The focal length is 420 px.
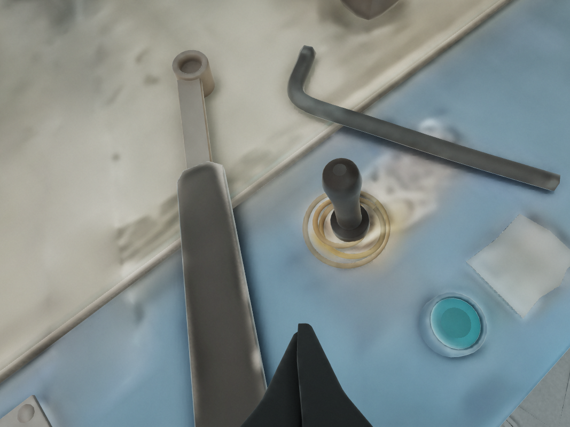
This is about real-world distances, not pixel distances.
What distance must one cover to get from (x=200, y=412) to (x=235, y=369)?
0.074ft

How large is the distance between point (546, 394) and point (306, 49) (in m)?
0.665

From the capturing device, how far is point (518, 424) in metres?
0.622

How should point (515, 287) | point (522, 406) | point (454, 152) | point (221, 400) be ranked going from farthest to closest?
point (522, 406), point (454, 152), point (515, 287), point (221, 400)

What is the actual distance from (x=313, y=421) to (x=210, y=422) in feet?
0.445

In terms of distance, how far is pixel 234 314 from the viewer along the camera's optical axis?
0.196 metres

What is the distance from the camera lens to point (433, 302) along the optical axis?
197 mm

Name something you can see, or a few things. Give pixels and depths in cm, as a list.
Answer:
- teal button (448, 318): 19.4 cm
- dark handled wrench (206, 267): 20.3 cm
- dark grey hex key (306, 102): 24.1 cm
- off-white paper scrap (520, 254): 21.4 cm

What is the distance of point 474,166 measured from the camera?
9.02 inches

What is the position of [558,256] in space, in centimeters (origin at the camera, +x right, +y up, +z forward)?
(14.2, -2.2, 21.2)

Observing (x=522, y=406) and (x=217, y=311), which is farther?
(x=522, y=406)

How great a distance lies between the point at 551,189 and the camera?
22.4cm

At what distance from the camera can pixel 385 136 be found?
0.236 meters

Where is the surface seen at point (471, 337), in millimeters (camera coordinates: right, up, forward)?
(86, -57, 191)

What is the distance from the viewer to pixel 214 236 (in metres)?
0.208

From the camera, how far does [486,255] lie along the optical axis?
21.4 centimetres

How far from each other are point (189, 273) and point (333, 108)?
0.120 metres

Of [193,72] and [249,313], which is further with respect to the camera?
[193,72]
